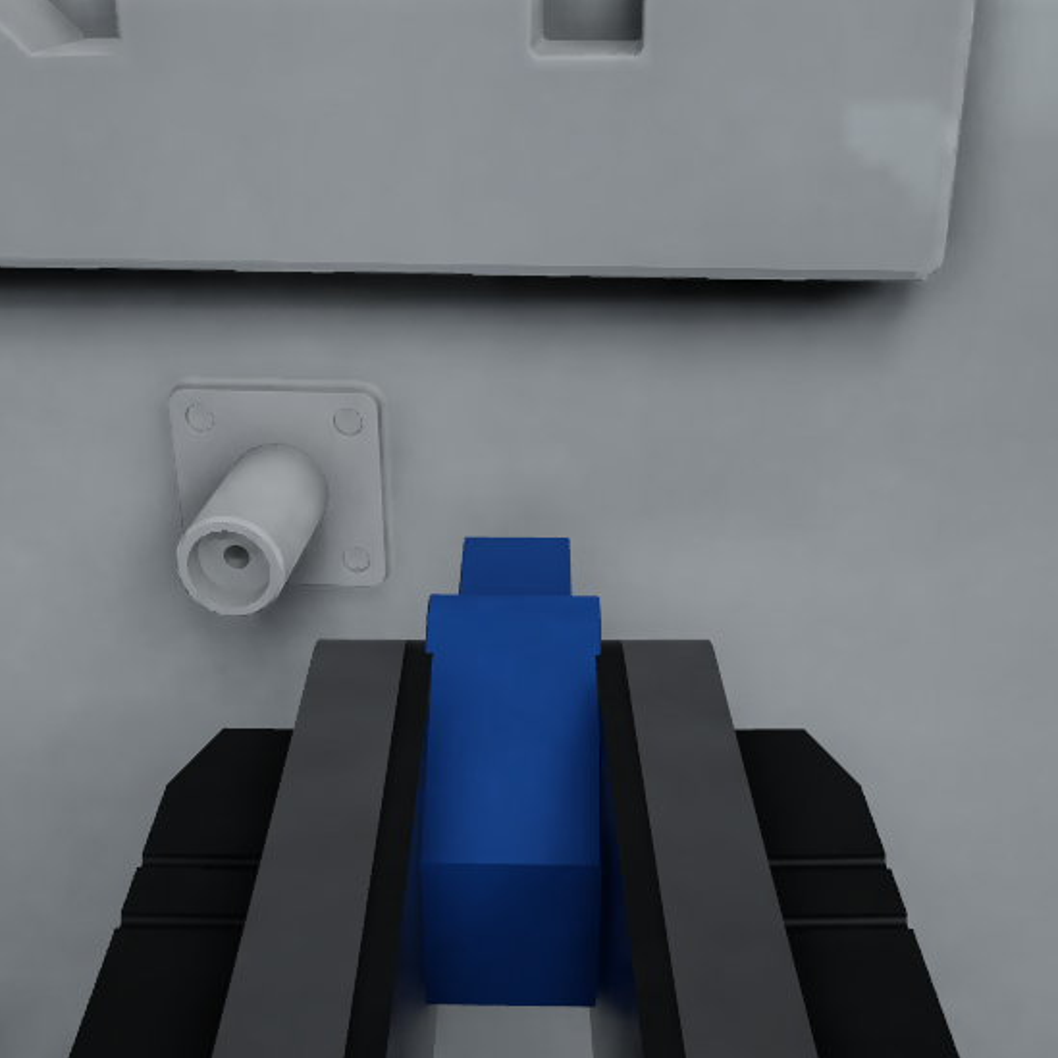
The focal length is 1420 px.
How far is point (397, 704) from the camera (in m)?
0.074
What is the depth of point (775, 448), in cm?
11.5
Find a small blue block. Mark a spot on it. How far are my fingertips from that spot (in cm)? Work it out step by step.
Where the fingertips would meet: pixel (511, 843), depth ≈ 8.1 cm
Small blue block: pixel (484, 810), depth ≈ 7.2 cm
Ahead = object depth - fingertip depth = 7.2 - 8.1 = -0.9 cm
Right of the fingertips ≈ -0.1 cm
Down from the fingertips ≈ -0.3 cm
Distance = √(ahead² + right² + down²) = √((-0.9)² + (-0.1)² + (-0.3)²) = 1.0 cm
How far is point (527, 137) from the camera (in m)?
0.099
